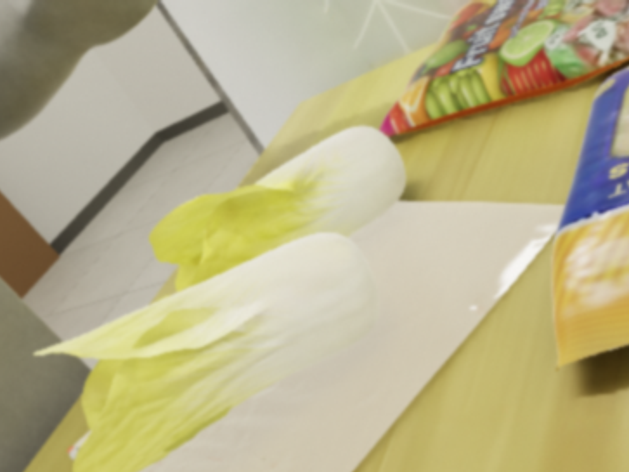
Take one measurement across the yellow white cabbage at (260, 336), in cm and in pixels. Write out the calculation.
Actual span ≈ 18.6 cm
Edges: (85, 413), (376, 286)
Span in the image = √((376 - 85)² + (413 - 286)²) = 318 px
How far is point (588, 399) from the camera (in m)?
0.32
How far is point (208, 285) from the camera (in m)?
0.41
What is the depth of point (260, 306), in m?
0.39
